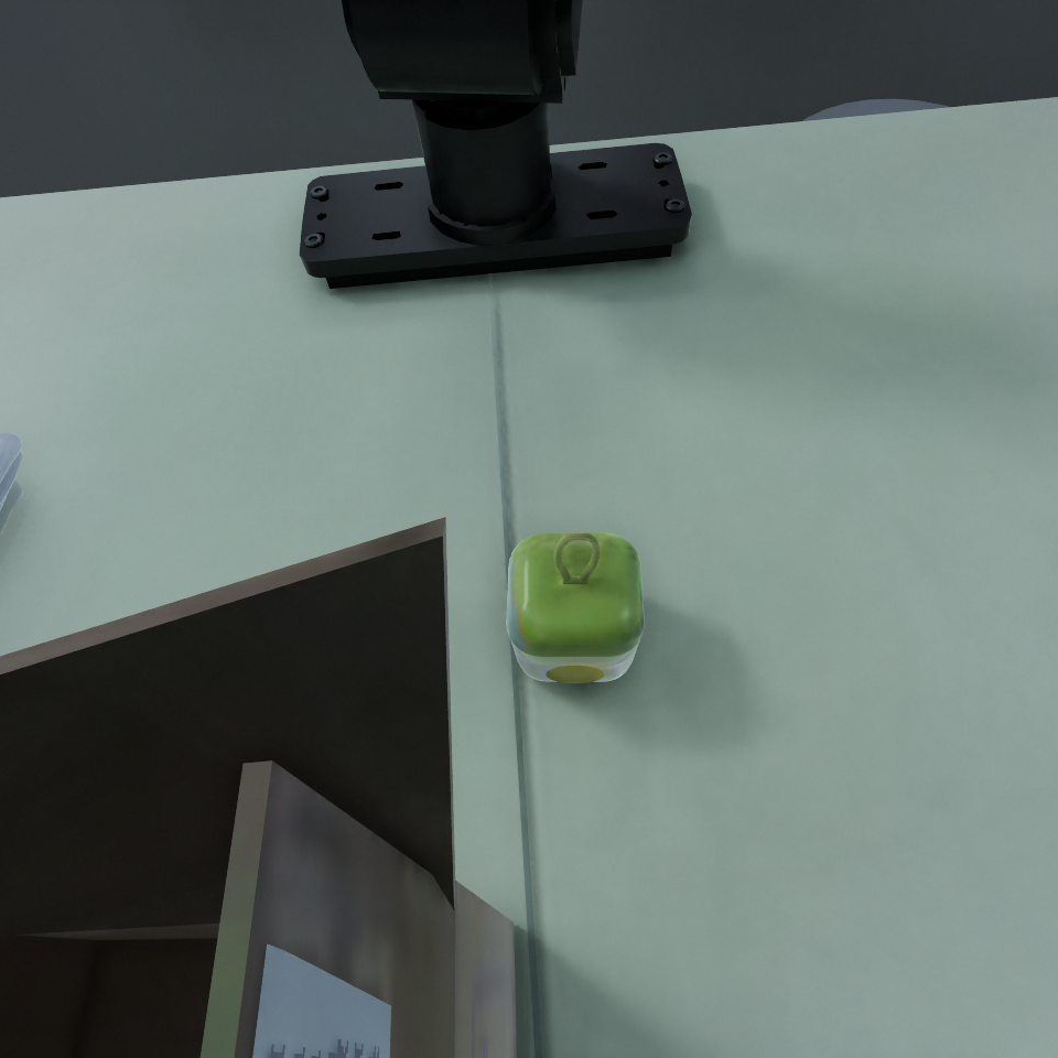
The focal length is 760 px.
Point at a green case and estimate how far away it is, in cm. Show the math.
Position in the image: (595, 596)
Edge pixels: (507, 594), (642, 594)
Span in the image = 642 − 507 = 135 px
Actual span ≈ 4.6 cm
Depth = focal length × actual span / span in the image = 760 × 4.6 / 135 = 25.9 cm
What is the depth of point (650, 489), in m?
0.325
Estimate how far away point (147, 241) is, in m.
0.429
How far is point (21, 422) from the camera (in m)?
0.366
